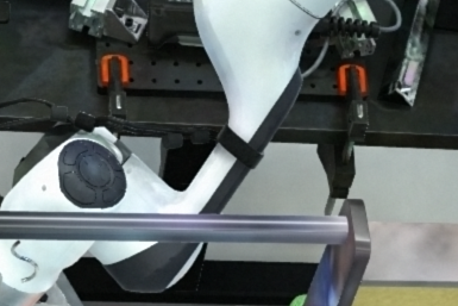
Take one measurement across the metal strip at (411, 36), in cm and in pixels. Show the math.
Actual span: about 4.0 cm
Edges: (395, 32), (429, 41)
Span in pixels = sqrt((429 - 395)^2 + (41 - 32)^2) = 35 px
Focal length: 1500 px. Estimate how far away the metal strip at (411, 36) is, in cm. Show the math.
Distance = focal length * actual span / span in pixels = 1500 * 4.0 / 35 = 171.4 cm
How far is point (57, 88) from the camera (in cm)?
166.9
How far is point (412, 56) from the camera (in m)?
1.704
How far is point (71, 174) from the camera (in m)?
1.294
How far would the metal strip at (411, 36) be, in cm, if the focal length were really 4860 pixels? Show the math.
Distance = focal length * actual span / span in pixels = 4860 * 4.0 / 35 = 555.4 cm
